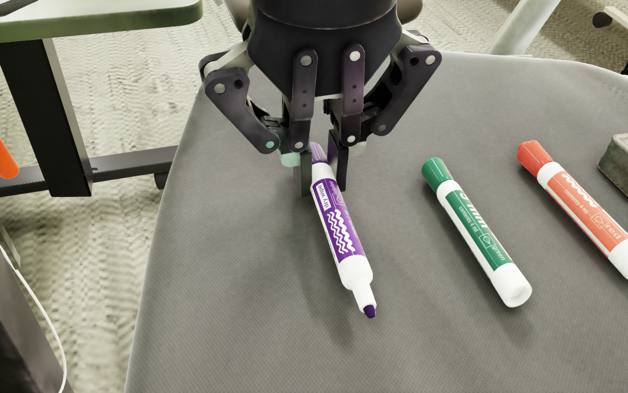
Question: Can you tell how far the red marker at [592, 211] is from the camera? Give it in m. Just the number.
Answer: 0.34

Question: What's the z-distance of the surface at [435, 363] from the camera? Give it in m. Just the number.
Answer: 0.27

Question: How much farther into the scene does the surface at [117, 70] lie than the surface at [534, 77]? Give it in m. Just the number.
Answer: 1.47

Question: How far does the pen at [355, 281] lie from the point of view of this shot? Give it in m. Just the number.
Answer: 0.29

